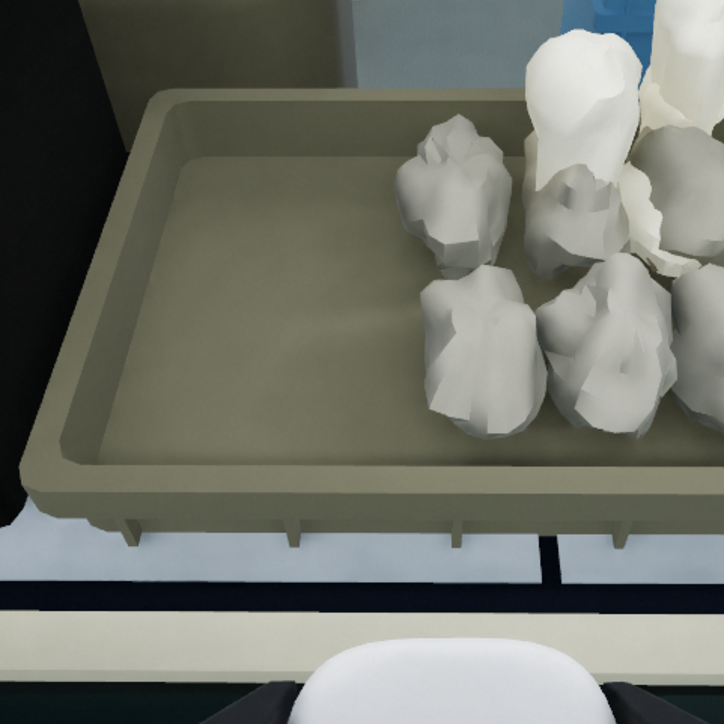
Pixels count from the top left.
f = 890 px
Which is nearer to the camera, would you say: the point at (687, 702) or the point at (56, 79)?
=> the point at (687, 702)
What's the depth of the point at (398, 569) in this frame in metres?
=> 0.445 m
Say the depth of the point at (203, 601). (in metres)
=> 0.443 m
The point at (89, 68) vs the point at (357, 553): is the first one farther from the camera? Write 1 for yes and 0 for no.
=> 1
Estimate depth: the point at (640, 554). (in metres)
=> 0.441 m
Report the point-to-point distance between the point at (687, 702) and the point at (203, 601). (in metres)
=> 0.238 m
